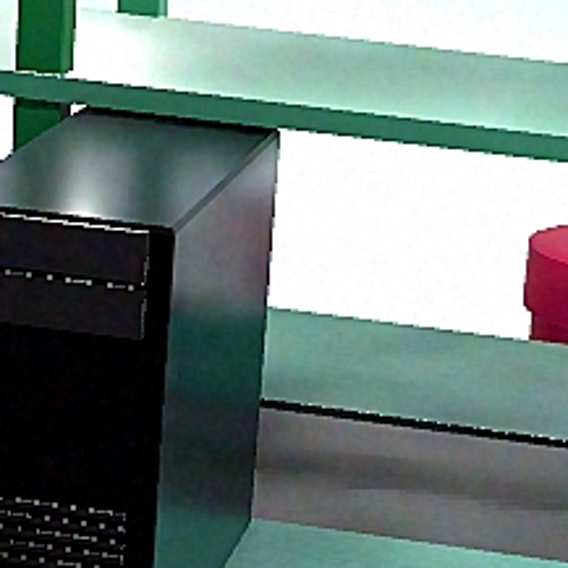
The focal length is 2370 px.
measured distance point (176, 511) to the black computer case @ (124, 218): 0.27 m
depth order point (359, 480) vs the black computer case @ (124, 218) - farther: point (359, 480)
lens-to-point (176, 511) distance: 1.94 m
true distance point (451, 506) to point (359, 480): 0.11 m
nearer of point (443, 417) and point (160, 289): point (160, 289)
